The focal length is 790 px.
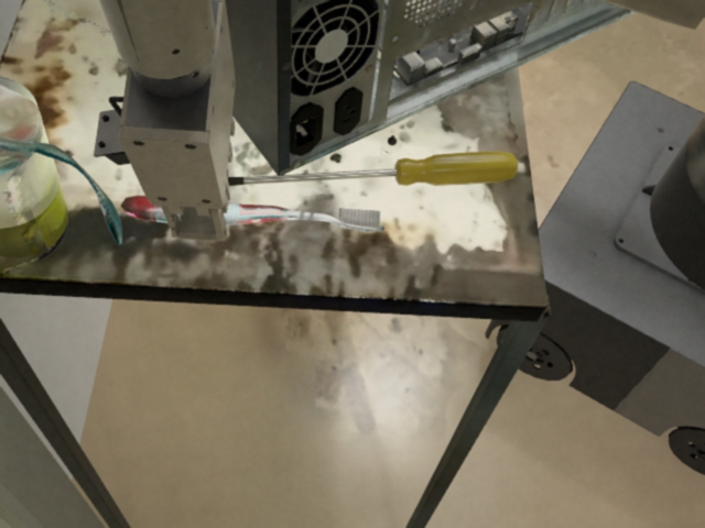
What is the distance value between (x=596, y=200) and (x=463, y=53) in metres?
0.712

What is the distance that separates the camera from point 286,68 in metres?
0.511

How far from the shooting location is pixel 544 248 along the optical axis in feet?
4.055

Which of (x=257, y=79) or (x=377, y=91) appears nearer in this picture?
(x=257, y=79)

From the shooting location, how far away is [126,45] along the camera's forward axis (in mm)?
320

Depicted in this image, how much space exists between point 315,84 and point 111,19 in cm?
25.2

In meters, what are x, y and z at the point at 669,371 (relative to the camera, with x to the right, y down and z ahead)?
(0.478, 0.162, 1.195)

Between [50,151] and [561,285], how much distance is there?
0.900 metres

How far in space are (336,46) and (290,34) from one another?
0.049 m

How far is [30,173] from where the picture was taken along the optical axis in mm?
483

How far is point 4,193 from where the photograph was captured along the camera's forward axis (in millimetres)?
480

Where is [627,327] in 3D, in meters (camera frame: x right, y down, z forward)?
(0.408, 0.094, 1.175)

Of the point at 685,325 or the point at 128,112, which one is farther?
the point at 685,325

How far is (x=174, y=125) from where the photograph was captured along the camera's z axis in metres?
0.355

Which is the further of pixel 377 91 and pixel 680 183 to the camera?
pixel 377 91

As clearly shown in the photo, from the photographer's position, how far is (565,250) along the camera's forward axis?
4.057ft

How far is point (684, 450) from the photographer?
4.353 ft
